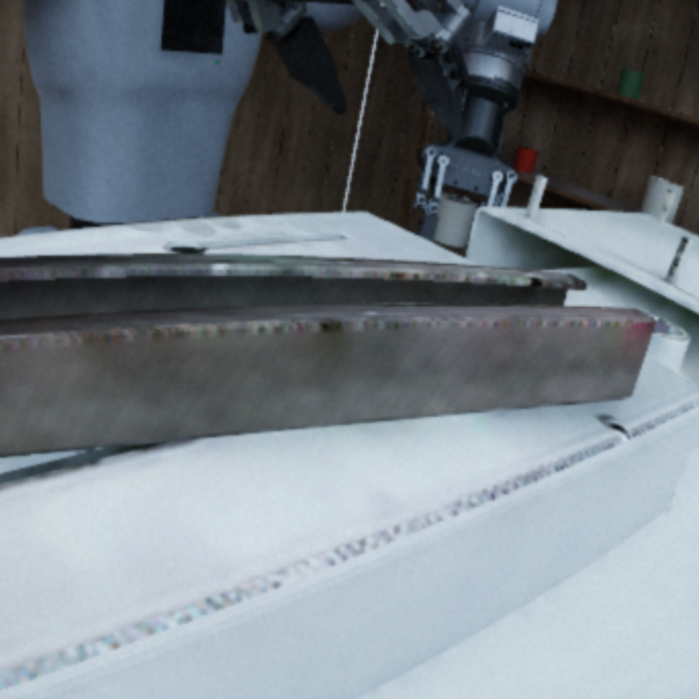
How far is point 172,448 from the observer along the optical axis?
13.1 cm

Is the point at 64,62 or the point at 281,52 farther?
the point at 64,62

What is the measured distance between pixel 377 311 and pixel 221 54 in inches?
24.08

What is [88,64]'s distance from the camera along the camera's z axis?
1.962 ft

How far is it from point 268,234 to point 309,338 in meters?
0.148

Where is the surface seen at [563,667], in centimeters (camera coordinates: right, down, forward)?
(6.1, 8.8, 17.6)

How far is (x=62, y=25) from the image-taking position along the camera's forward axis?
583 mm

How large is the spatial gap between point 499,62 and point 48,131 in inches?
18.78

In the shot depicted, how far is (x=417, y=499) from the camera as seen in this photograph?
0.130 meters

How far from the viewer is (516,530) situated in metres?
0.147

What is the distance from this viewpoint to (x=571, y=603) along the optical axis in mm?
184

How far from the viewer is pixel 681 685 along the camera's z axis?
22.5cm

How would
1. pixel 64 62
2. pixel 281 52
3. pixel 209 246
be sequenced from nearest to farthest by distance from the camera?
1. pixel 209 246
2. pixel 281 52
3. pixel 64 62

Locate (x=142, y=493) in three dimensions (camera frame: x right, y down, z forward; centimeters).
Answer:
(-3.7, 2.5, 11.7)

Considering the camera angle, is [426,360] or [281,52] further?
[281,52]

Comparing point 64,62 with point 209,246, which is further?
point 64,62

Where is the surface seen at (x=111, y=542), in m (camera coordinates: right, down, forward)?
(-0.039, 0.030, 0.105)

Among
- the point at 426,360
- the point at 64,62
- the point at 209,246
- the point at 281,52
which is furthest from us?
the point at 64,62

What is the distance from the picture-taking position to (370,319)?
13.6 centimetres

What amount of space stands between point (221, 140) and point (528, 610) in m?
0.660

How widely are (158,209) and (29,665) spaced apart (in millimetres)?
679

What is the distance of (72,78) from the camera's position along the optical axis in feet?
2.000

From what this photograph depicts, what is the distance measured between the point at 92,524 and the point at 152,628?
0.080 ft
